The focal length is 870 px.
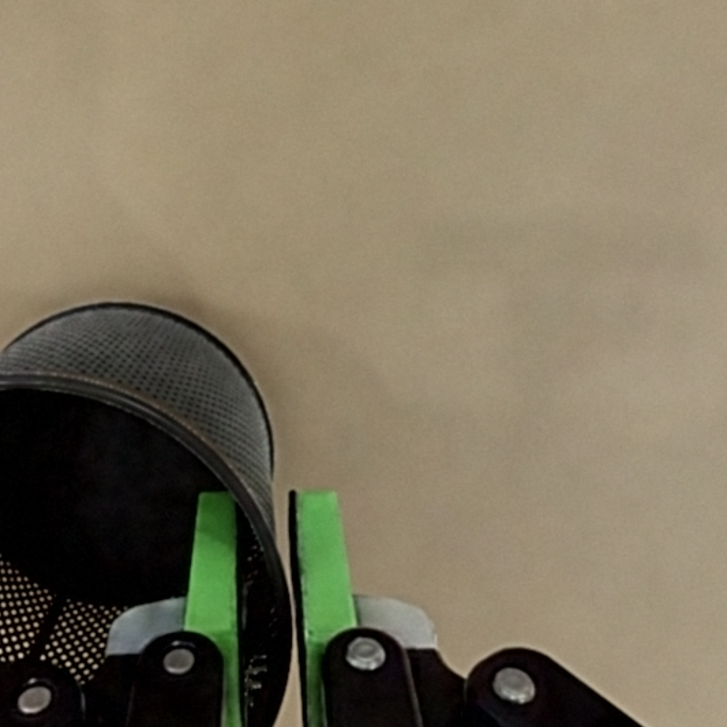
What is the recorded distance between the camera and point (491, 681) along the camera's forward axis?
0.118 metres

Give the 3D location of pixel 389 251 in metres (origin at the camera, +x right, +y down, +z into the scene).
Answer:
(0.007, -0.034, 0.259)

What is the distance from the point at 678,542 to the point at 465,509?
6.5 cm

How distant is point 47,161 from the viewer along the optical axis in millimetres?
242

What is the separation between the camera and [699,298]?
0.272 m

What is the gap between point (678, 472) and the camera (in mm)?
281

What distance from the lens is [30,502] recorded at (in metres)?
0.226

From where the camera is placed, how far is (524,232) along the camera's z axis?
0.860 feet

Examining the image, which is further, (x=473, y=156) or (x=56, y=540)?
(x=473, y=156)

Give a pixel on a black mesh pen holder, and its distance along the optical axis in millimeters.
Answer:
(176, 419), 131 millimeters

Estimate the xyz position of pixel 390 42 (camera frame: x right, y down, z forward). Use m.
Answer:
(0.008, -0.094, 0.248)

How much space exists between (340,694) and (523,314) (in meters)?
0.170

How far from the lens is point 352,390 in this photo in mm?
265

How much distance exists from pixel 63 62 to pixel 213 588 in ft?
0.564

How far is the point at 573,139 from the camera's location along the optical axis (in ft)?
0.849

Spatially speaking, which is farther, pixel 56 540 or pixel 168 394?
pixel 56 540

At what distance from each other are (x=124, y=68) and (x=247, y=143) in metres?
0.042
